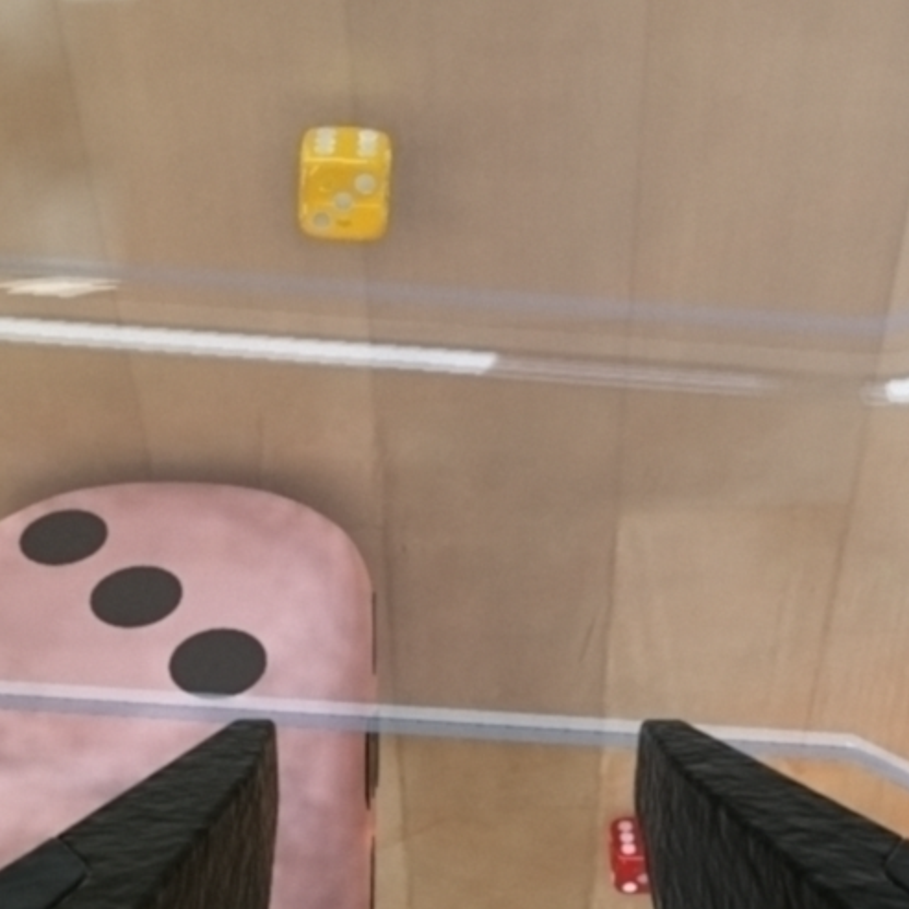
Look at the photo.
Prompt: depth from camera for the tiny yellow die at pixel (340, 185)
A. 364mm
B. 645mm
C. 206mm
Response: C. 206mm

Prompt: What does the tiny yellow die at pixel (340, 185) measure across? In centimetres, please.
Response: 1.4cm

